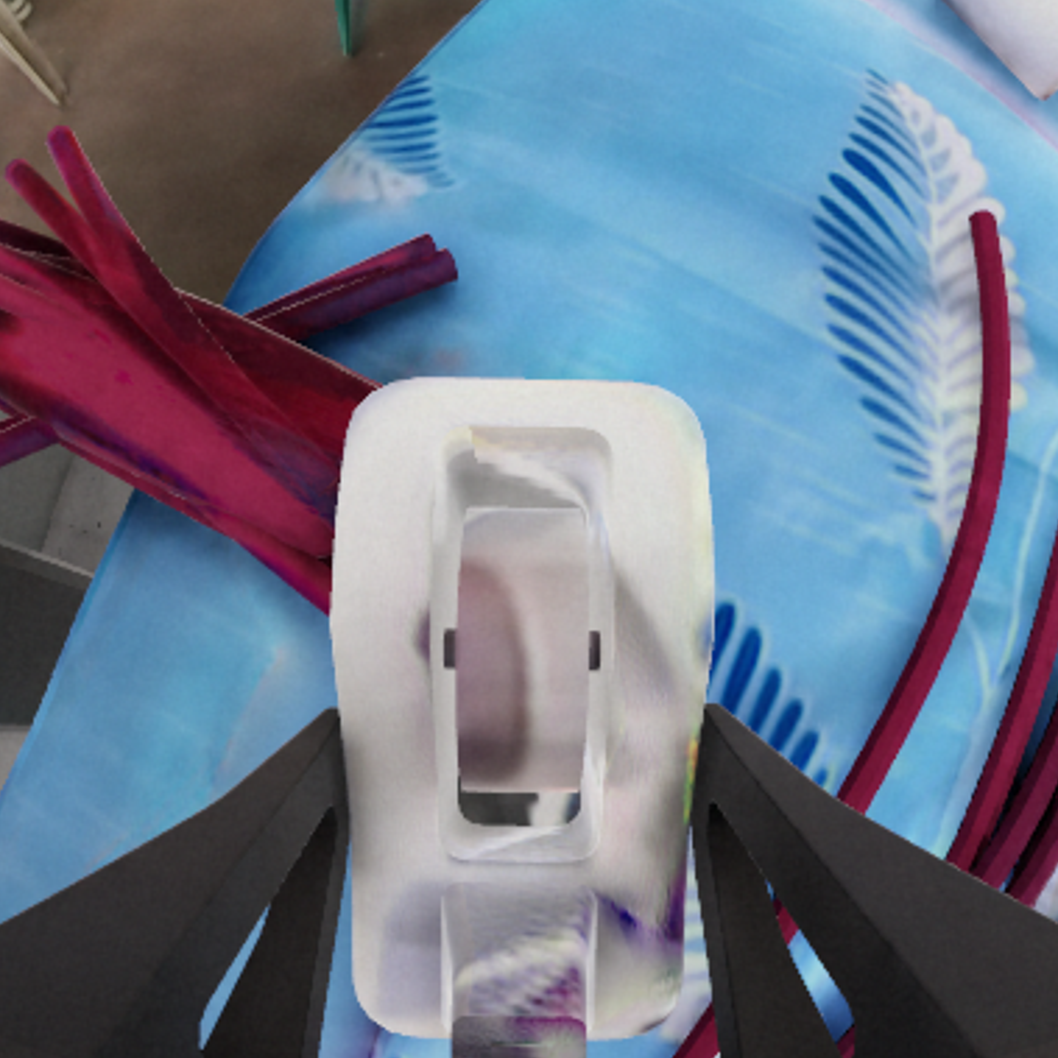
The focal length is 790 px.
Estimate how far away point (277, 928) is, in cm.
8.9
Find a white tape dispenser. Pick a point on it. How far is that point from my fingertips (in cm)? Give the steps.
Where the fingertips would meet: at (520, 741), depth ≈ 11.2 cm
White tape dispenser: at (554, 844), depth ≈ 11.4 cm
Ahead = object depth − fingertip depth = 11.4 − 11.2 = 0.2 cm
Right of the fingertips ≈ 0.5 cm
Down from the fingertips ≈ 1.8 cm
Distance = √(ahead² + right² + down²) = √(0.2² + 0.5² + 1.8²) = 1.9 cm
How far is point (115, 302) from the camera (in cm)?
14.4
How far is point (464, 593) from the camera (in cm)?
9.5
